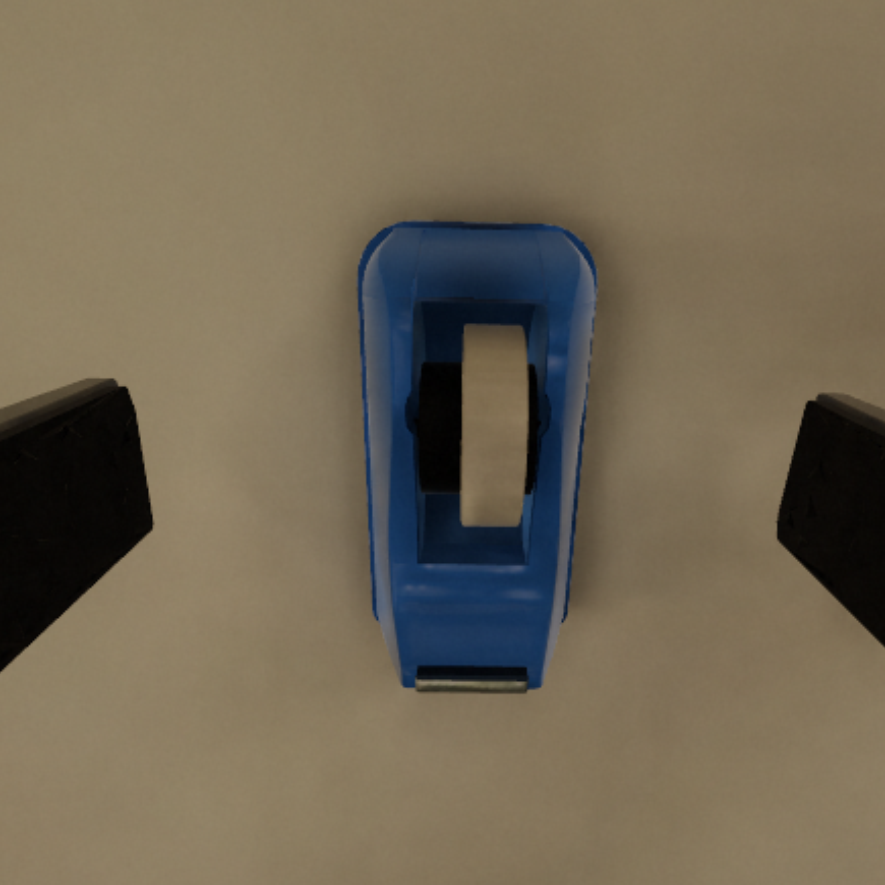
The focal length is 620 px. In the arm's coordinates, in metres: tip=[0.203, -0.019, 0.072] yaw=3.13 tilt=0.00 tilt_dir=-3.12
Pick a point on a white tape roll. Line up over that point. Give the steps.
White tape roll: at (499, 489)
Going straight down, the gripper lands at: (468, 430)
Error right in the picture ~ 0.006 m
Error up in the picture ~ -0.012 m
Picture right, in the arm's axes = (cos(yaw), sin(yaw)) = (cos(3.13), sin(3.13)) = (-1.000, 0.012)
Picture up, in the arm's axes = (-sin(yaw), cos(yaw)) = (-0.012, -1.000)
Move = error right * picture right + error up * picture up = 0.006 * (-1.000, 0.012) + (-0.012) * (-0.012, -1.000) = (-0.006, 0.012) m
Target = tip + move = (0.203, -0.019) + (-0.006, 0.012) = (0.197, -0.007) m
Length of the move = sqrt((-0.006)**2 + 0.012**2) = 0.013 m
Lined up to begin with (within 0.02 m)? 0.013 < 0.02, so yes
